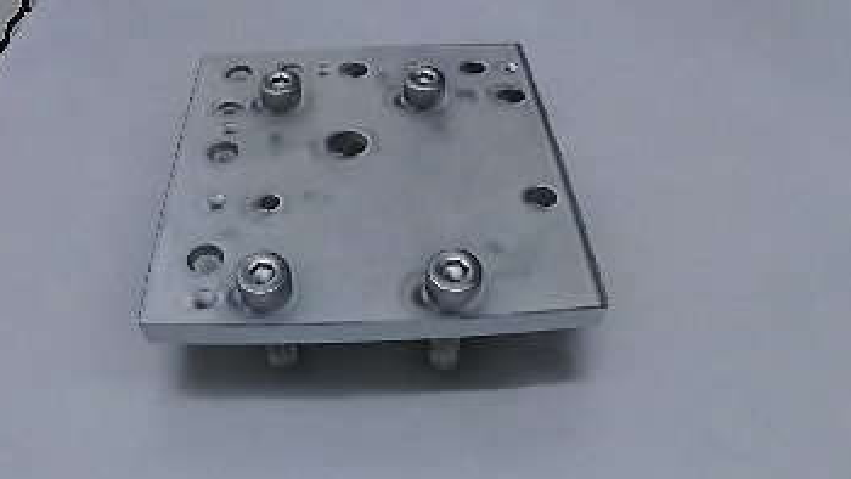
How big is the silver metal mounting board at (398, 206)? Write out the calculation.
True size ≈ 11.6 cm
Edges: (162, 210), (578, 204)
Apparent size = √((578 - 162)² + (210 - 204)²) = 416 px
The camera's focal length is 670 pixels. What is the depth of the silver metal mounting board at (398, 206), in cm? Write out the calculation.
Distance = focal length · true size / apparent size = 670 · 11.6 / 416 = 18.7 cm
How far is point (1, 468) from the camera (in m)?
0.157
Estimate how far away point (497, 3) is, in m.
0.325
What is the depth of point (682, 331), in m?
0.185
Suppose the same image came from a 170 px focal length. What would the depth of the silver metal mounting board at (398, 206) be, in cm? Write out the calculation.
Distance = focal length · true size / apparent size = 170 · 11.6 / 416 = 4.7 cm
